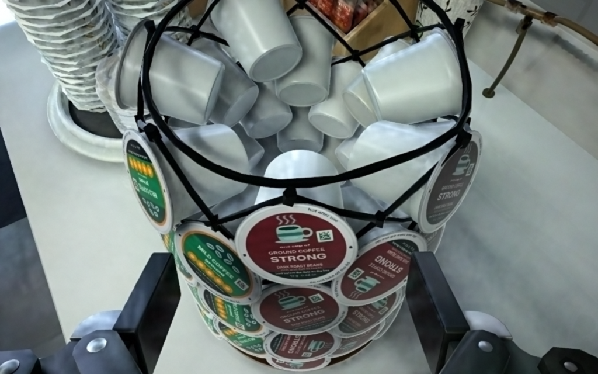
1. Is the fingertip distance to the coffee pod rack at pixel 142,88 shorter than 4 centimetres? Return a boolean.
False
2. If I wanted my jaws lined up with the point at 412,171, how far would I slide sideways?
2.0 inches to the right.
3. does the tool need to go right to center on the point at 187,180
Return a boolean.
False
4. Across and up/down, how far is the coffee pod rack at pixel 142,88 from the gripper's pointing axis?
2.5 inches to the left; 2.1 inches up.
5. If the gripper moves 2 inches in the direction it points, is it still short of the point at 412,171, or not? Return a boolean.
False
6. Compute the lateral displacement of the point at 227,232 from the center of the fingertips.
1.1 inches to the left.
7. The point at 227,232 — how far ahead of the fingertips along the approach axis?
0.6 inches.
